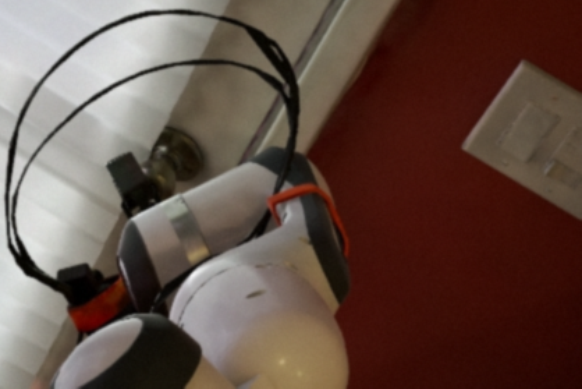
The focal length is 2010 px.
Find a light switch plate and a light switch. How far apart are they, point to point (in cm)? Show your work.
Light switch plate: pixel (492, 123), depth ≈ 175.1 cm
Light switch: pixel (538, 127), depth ≈ 173.1 cm
Difference across the image ≈ 3.7 cm
Depth difference = 175.1 - 173.1 = 2.0 cm
Straight-line distance = √(difference across the image² + depth difference²) = √(3.7² + 2.0²) = 4.2 cm
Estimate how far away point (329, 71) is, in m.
1.778
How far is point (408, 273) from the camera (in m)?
1.929
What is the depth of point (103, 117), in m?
1.928
